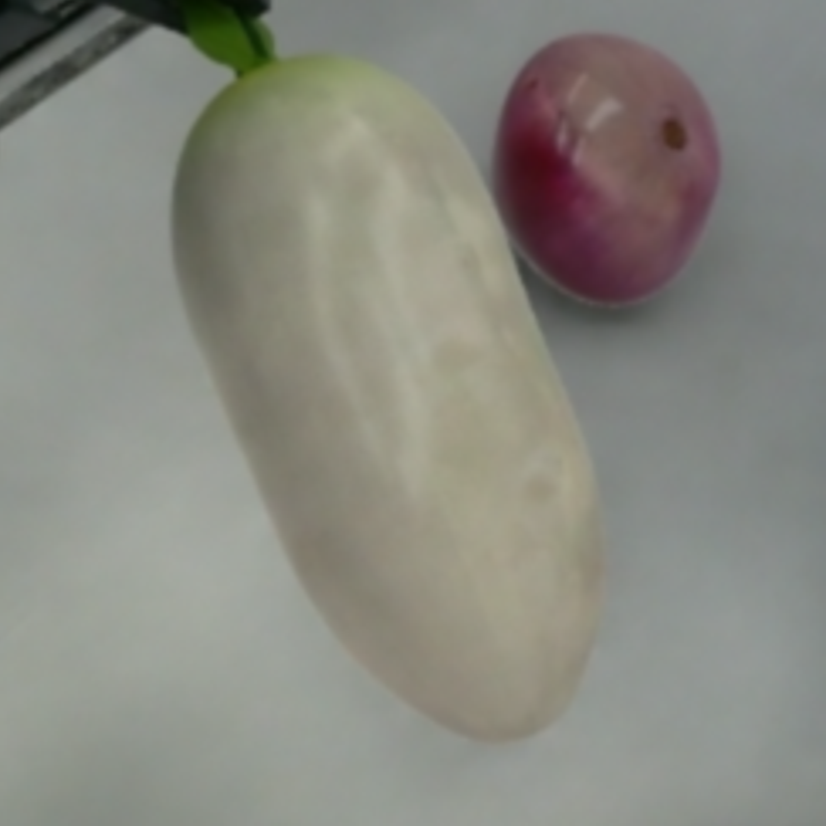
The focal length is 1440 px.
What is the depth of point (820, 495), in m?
0.461
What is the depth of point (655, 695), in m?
0.422
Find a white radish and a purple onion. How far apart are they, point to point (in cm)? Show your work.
White radish: at (323, 384), depth ~ 23.4 cm
Purple onion: at (651, 177), depth ~ 44.4 cm
Difference across the image ~ 13.4 cm
Depth difference = 44.4 - 23.4 = 21.0 cm
Distance = sqrt(difference across the image**2 + depth difference**2) = sqrt(13.4**2 + 21.0**2) = 24.9 cm
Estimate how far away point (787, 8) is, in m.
0.568
